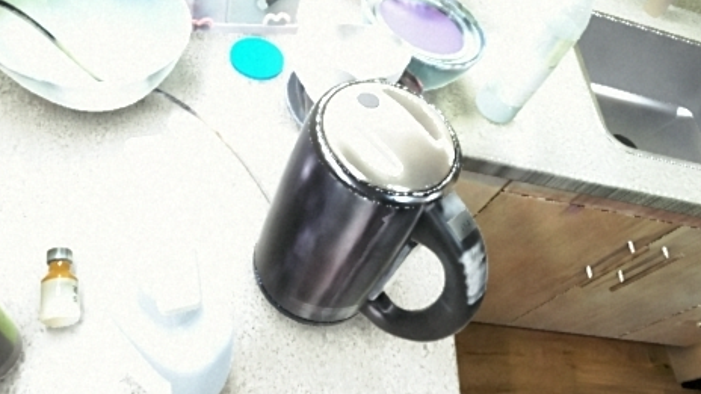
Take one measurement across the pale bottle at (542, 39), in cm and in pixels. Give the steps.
Real size ≈ 6.1 cm
Endpoints: (529, 28), (563, 57)
Size in the image = √((563 − 529)² + (57 − 28)²) = 45 px
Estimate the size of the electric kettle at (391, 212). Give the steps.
Real size ≈ 17.0 cm
Endpoints: (279, 180), (483, 238)
Size in the image = √((483 − 279)² + (238 − 180)²) = 212 px
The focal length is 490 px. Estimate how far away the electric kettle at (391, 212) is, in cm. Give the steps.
Distance from the camera = focal length × real size ÷ size in the image = 490 × 17.0 ÷ 212 = 39.3 cm
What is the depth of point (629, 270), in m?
1.158
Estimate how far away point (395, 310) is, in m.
0.495
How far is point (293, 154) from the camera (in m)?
0.390
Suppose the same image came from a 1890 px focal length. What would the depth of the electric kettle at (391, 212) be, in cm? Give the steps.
Distance from the camera = focal length × real size ÷ size in the image = 1890 × 17.0 ÷ 212 = 151.6 cm
